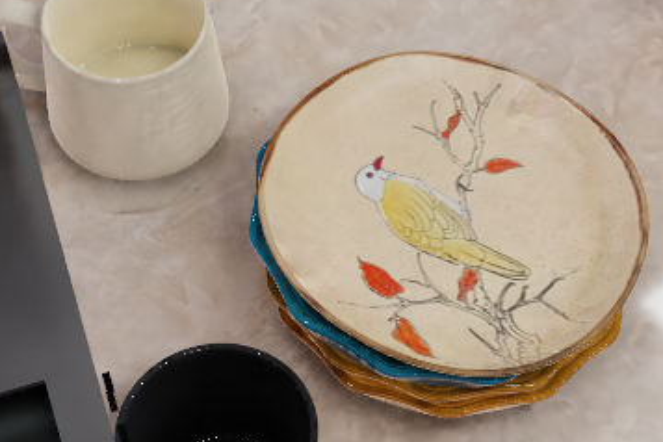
Input: How far off is the cream mug at (119,108) from the cream plate at (489,212)?
Output: Straight-line distance, the cream plate at (489,212) to the cream mug at (119,108): 202 millimetres.
Input: The cream plate at (489,212) width?
Output: Edge to edge, the cream plate at (489,212) spans about 198 millimetres.
Input: how far away is the cream plate at (489,212) from the camera in this shot
Output: Looking through the camera, the cream plate at (489,212) is about 769 millimetres away.
Input: please estimate depth for the cream mug at (119,108)
Output: The z-distance from the camera to the cream mug at (119,108) is 780 millimetres.
